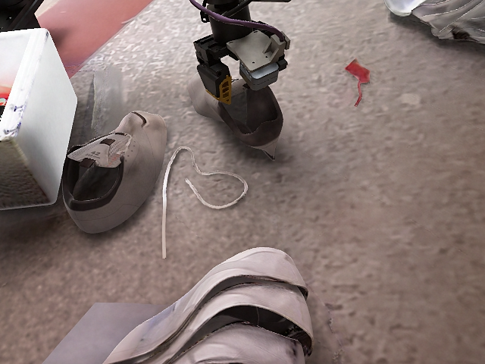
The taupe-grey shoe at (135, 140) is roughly 12.7 centimetres across.
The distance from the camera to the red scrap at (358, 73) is 85.3 centimetres.
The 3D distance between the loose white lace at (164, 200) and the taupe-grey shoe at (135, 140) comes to 10.3 centimetres.
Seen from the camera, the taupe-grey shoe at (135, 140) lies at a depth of 71.1 centimetres.
